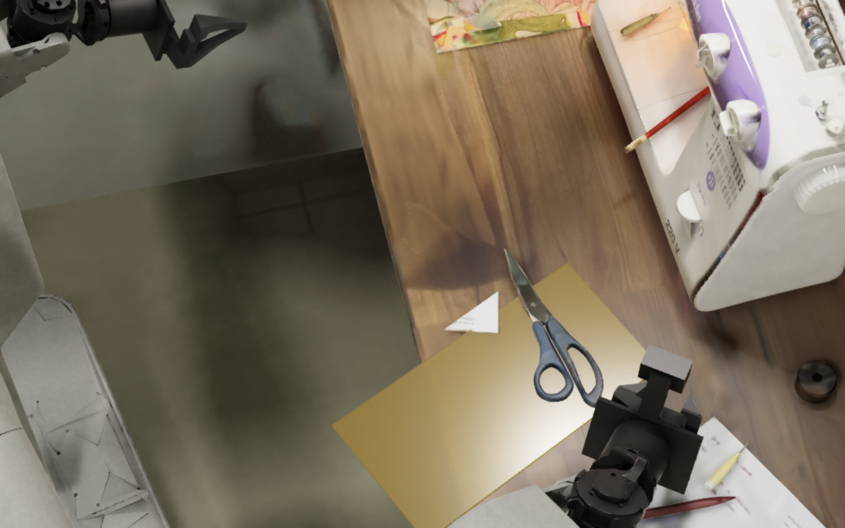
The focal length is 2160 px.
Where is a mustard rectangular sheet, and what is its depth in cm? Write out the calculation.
Location: (427, 423)
Opposite edges: (424, 360), (508, 481)
Apparent size = sqrt((508 - 424)**2 + (481 - 360)**2) = 147 px
Actual size ~ 15.1 cm
Depth = focal length * actual size / apparent size = 2160 * 15.1 / 147 = 221.9 cm
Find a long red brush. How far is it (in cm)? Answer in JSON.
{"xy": [629, 148], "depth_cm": 215.8}
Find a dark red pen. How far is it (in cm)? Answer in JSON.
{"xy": [650, 511], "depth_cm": 206.0}
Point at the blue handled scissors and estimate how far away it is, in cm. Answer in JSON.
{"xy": [523, 294], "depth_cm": 217.3}
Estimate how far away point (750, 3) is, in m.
2.014
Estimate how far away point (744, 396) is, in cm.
212.9
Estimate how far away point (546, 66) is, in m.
2.315
